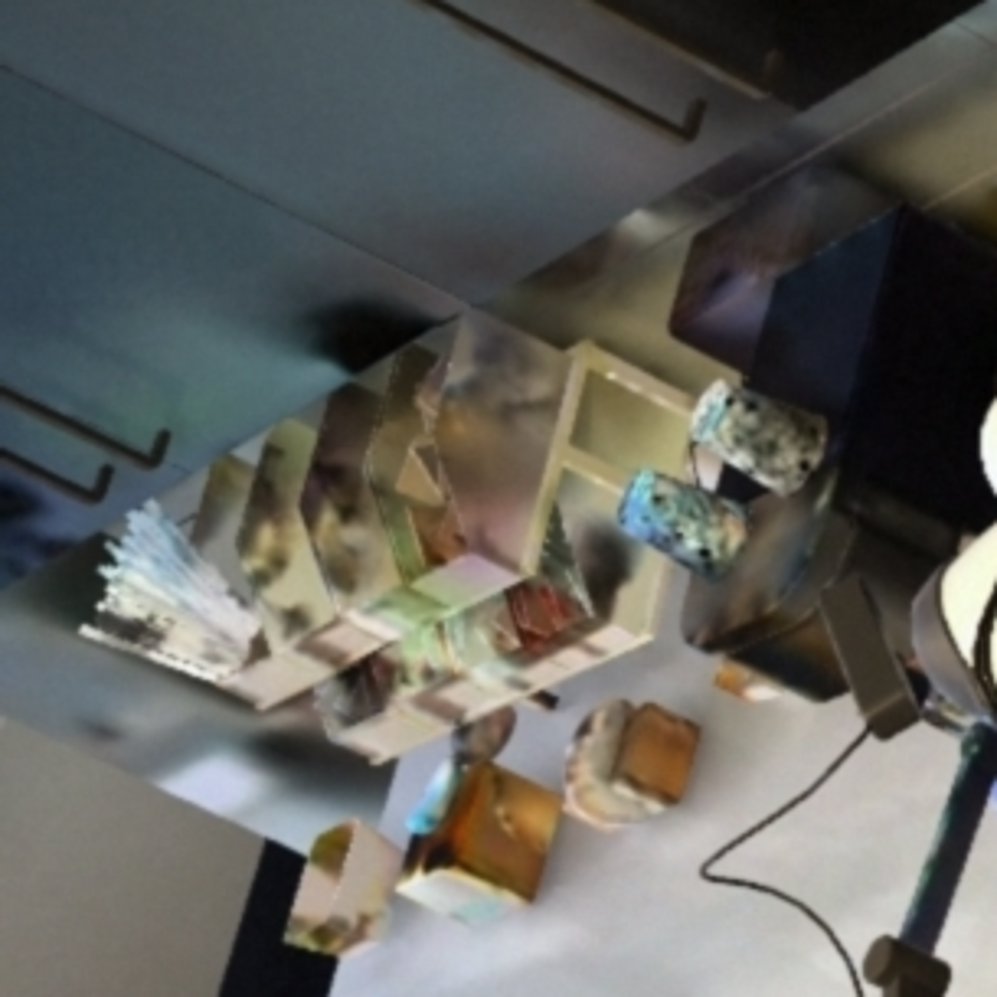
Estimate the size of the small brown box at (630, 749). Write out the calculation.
Actual size ≈ 11.3 cm
Edges: (608, 830), (644, 703)
Apparent size = √((644 − 608)² + (830 − 703)²) = 132 px
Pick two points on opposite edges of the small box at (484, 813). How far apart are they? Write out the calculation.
Actual size ≈ 12.1 cm
Edges: (428, 786), (549, 846)
Apparent size = √((549 − 428)² + (846 − 786)²) = 135 px
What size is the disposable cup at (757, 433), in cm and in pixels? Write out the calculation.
Actual size ≈ 9.6 cm
Edges: (699, 405), (816, 463)
Apparent size = √((816 − 699)² + (463 − 405)²) = 131 px
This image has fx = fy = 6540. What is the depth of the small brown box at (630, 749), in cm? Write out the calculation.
Depth = focal length × actual size ÷ apparent size = 6540 × 11.3 ÷ 132 = 559.9 cm
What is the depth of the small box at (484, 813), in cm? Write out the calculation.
Depth = focal length × actual size ÷ apparent size = 6540 × 12.1 ÷ 135 = 586.2 cm
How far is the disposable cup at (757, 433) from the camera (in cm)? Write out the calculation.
Depth = focal length × actual size ÷ apparent size = 6540 × 9.6 ÷ 131 = 479.3 cm
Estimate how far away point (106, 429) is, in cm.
499.8
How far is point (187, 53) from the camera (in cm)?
444.1
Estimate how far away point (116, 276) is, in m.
4.76
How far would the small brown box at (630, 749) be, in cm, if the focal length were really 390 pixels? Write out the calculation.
Depth = focal length × actual size ÷ apparent size = 390 × 11.3 ÷ 132 = 33.4 cm
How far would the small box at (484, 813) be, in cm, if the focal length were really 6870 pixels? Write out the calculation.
Depth = focal length × actual size ÷ apparent size = 6870 × 12.1 ÷ 135 = 615.8 cm
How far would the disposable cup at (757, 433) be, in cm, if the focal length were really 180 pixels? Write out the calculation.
Depth = focal length × actual size ÷ apparent size = 180 × 9.6 ÷ 131 = 13.2 cm
